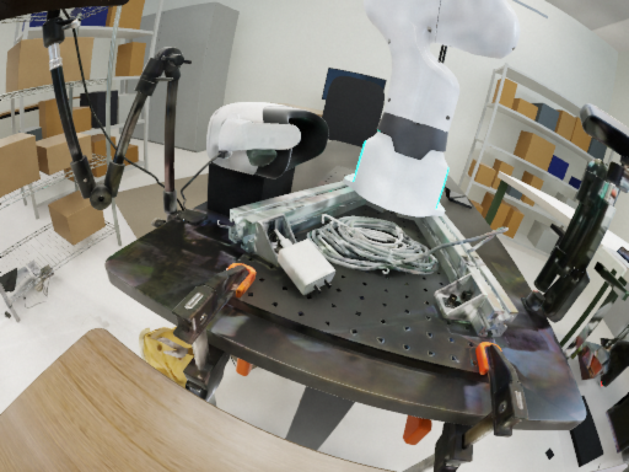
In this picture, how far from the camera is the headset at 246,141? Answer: 282 mm
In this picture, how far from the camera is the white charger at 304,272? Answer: 253 mm
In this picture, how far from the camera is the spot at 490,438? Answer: 715 mm
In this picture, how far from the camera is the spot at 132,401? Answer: 139 mm
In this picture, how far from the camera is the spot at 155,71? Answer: 238 mm
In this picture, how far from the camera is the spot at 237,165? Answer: 305 mm
